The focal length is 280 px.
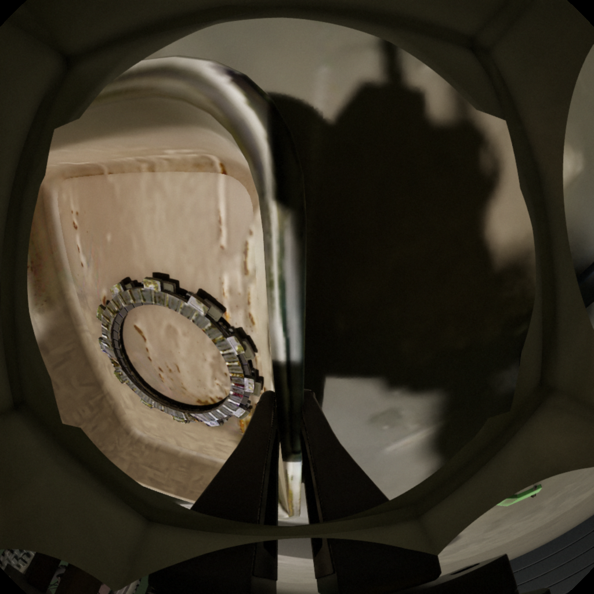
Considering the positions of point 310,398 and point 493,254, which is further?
point 493,254

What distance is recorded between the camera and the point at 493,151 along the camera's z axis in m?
0.096

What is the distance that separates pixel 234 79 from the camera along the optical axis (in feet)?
0.132

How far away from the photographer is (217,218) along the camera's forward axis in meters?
0.126

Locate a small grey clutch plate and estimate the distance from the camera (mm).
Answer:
(198, 316), 141 mm

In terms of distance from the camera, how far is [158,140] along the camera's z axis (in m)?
0.080

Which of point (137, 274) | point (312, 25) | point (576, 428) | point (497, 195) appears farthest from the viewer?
point (137, 274)

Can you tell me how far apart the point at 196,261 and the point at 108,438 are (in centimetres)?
21.1

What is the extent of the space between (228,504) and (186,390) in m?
0.154

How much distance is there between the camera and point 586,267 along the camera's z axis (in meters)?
0.108

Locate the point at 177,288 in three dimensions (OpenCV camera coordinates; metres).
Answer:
(-0.068, -0.005, 0.146)

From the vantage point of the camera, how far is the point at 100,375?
0.191 metres

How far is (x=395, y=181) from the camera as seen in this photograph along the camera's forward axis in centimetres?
11.1

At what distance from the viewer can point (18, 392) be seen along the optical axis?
1.1 cm

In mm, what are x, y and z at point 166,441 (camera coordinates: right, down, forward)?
(-127, 140, 224)

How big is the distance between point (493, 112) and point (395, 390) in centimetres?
17.5

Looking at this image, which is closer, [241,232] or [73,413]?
[241,232]

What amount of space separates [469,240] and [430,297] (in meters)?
0.037
